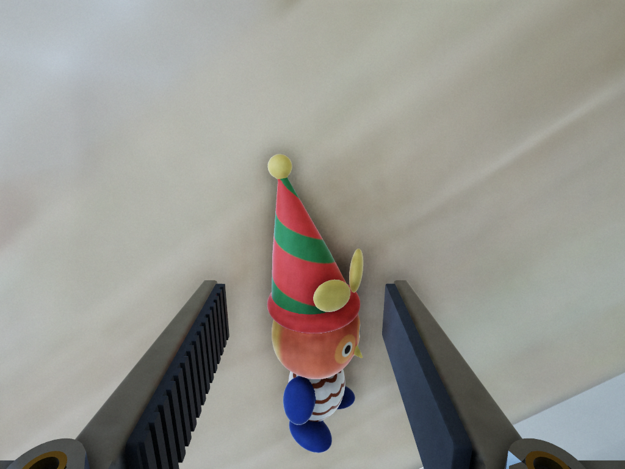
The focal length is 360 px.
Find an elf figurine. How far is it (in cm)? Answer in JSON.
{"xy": [306, 334], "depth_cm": 11.3}
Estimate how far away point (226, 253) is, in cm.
13.7
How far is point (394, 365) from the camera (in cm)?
10.8
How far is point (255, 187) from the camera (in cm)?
12.9
